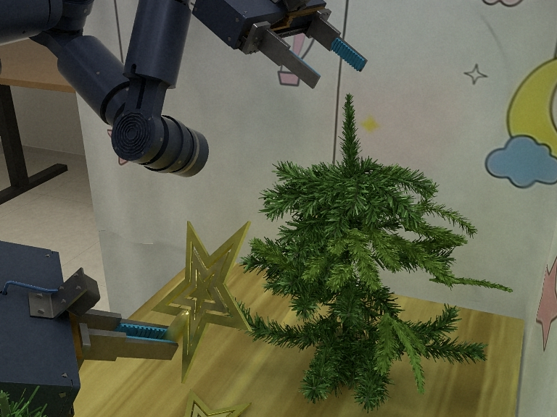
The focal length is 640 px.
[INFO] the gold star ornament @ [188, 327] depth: 54.1 cm
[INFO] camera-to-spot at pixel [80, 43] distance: 96.2 cm
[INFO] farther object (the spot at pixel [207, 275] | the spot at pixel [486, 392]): the spot at pixel [486, 392]
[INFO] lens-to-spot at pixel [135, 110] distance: 85.5 cm
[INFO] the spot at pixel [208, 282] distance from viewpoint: 53.7 cm
